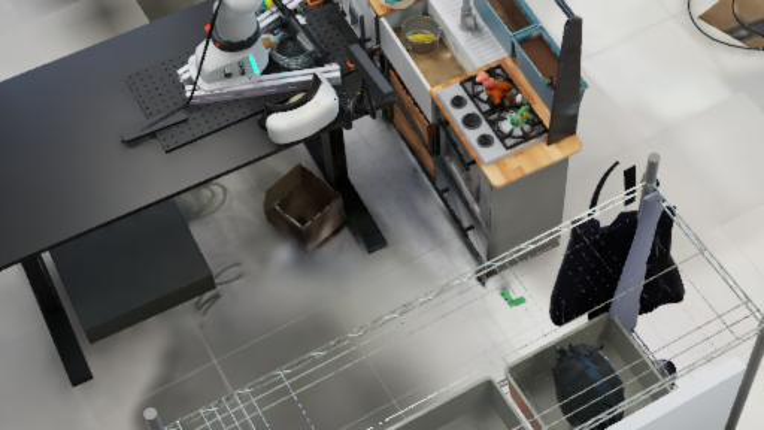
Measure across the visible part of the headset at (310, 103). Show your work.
Actual size: about 21.4 cm
Edges: (268, 131), (333, 89)
Size in the image = sqrt((333 - 268)^2 + (131 - 89)^2) = 77 px
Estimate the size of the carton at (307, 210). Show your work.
Actual size: about 23.7 cm
Edges: (279, 179), (328, 234)
Size in the image = sqrt((328 - 279)^2 + (234 - 179)^2) = 74 px
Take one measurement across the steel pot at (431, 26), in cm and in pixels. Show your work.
Actual size: about 11.9 cm
Edges: (401, 34), (440, 34)
Size in the image = 440 - 401 = 39 px
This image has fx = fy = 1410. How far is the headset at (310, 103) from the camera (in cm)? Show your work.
Depth = focal length * actual size / size in the image = 1410 * 21.4 / 77 = 391.9 cm
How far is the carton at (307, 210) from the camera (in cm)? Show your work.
Depth = focal length * actual size / size in the image = 1410 * 23.7 / 74 = 451.6 cm
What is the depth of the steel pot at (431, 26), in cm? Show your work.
Depth = focal length * actual size / size in the image = 1410 * 11.9 / 39 = 430.2 cm
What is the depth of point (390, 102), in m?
3.927
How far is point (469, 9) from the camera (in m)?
4.186
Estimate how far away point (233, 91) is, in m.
3.909
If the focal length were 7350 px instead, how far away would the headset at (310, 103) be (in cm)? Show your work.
Depth = focal length * actual size / size in the image = 7350 * 21.4 / 77 = 2042.7 cm
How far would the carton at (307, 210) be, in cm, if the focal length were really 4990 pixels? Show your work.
Depth = focal length * actual size / size in the image = 4990 * 23.7 / 74 = 1598.1 cm
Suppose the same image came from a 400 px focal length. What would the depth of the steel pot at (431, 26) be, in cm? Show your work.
Depth = focal length * actual size / size in the image = 400 * 11.9 / 39 = 122.1 cm
